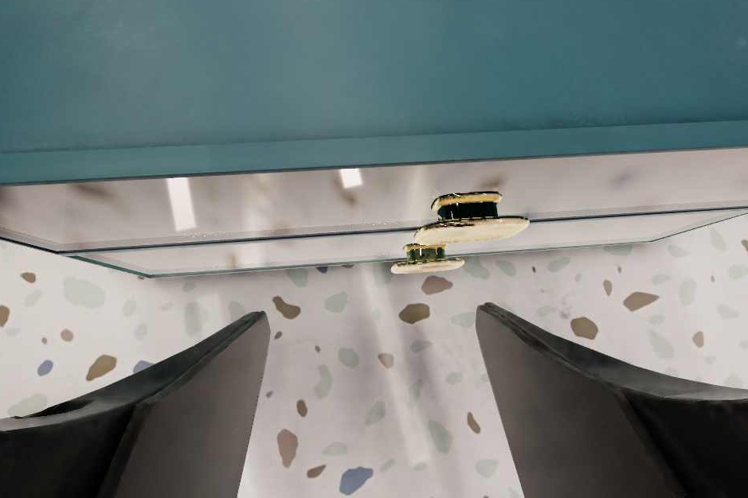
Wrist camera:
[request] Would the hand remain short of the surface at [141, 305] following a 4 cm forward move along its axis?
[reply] yes
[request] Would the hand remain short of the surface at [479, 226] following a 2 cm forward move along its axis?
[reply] no
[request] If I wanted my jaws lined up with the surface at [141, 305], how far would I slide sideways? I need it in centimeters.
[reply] left: 14.2 cm
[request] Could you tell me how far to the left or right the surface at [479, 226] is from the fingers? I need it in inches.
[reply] right: 1.4 in
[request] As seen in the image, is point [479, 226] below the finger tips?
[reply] no
